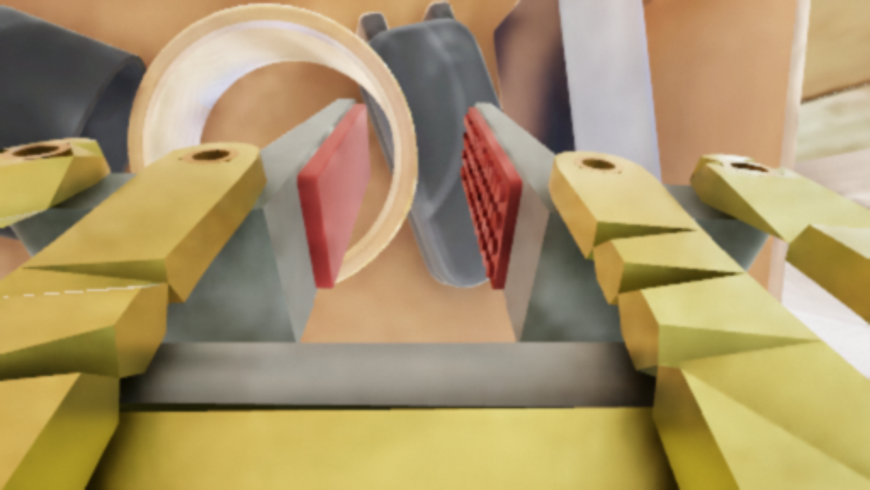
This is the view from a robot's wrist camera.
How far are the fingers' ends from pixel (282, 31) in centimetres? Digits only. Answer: 5.2
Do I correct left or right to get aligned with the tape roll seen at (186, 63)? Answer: left
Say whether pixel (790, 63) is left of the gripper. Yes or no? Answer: No.
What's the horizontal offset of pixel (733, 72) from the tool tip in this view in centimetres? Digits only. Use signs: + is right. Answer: 13.1
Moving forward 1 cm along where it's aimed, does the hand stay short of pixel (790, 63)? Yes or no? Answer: Yes.
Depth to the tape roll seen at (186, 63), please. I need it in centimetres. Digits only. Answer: 10.5
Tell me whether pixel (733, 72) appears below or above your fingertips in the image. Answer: Above.
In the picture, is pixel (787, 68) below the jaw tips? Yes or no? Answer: No.
